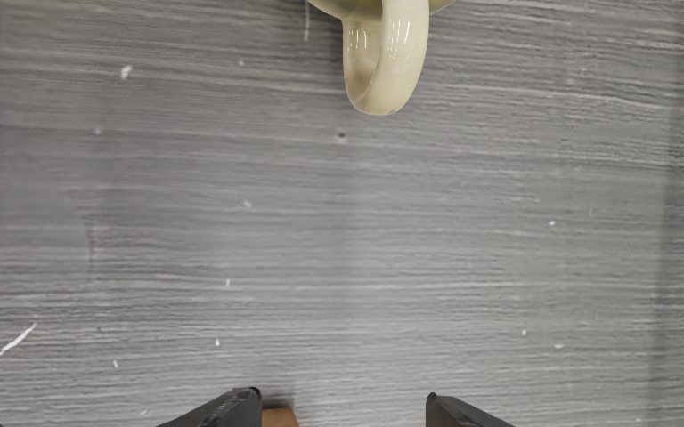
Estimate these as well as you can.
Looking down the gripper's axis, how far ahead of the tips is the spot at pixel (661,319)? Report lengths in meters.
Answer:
The spot at pixel (661,319) is 0.139 meters ahead.
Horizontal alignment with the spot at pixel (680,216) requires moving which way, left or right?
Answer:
Easy: right.
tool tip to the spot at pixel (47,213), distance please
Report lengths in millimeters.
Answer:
Distance is 166 millimeters.
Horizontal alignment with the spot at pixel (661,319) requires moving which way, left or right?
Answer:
right
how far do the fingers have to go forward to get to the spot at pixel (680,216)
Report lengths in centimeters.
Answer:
17.1 centimeters ahead.
